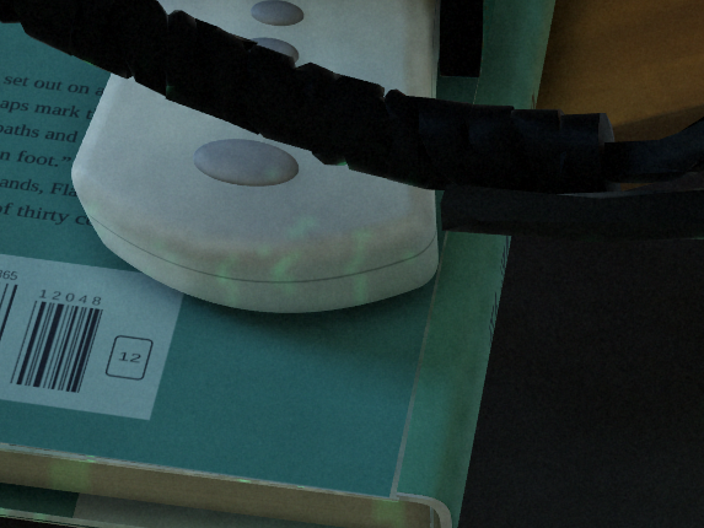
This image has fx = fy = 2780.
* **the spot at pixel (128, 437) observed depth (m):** 0.46
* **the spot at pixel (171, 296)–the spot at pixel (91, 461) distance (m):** 0.03
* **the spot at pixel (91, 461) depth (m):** 0.46
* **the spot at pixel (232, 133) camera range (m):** 0.45
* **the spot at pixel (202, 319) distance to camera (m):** 0.47
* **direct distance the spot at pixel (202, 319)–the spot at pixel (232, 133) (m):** 0.04
